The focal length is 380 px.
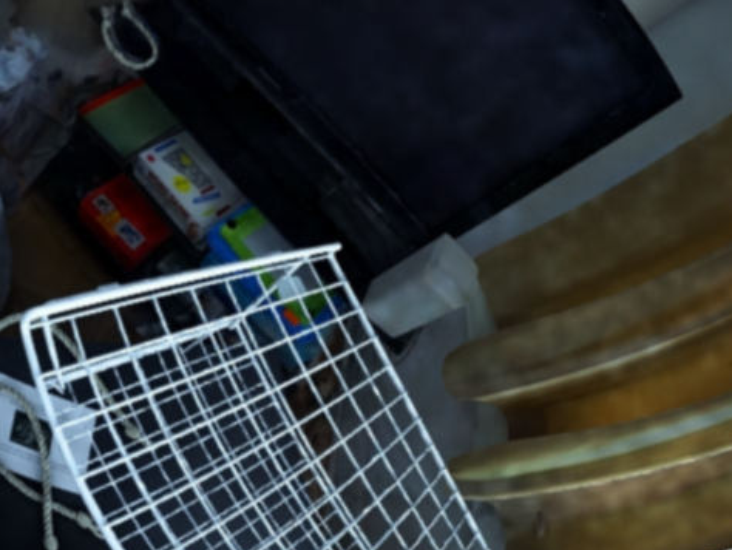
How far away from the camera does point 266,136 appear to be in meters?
0.74

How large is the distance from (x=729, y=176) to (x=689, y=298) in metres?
0.31

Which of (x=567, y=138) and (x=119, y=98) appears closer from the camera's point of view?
(x=567, y=138)

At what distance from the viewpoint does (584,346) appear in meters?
0.38

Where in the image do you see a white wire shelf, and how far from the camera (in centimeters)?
(291,288), 28.1 centimeters

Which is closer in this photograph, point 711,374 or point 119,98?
point 711,374

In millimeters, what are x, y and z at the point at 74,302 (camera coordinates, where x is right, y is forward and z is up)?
(-147, 153, -14)

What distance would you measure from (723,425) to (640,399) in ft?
0.76

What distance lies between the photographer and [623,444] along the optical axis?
30.5 centimetres

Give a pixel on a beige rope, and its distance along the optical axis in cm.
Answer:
(48,539), 28.0 cm

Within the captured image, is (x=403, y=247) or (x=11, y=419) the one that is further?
(x=403, y=247)

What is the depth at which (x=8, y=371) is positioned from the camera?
0.35 m

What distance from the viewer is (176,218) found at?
0.80 meters

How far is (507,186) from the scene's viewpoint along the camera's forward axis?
641 millimetres

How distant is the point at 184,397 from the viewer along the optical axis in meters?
0.53

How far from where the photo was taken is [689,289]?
0.29 meters

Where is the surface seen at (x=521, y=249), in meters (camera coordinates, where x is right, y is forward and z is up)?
(0.288, 0.666, 0.047)

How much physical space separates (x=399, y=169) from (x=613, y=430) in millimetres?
579

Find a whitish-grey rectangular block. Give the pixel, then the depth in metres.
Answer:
(400, 306), 0.690 metres

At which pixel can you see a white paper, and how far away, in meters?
(5,424), 0.317 meters

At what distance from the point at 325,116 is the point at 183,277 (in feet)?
1.96
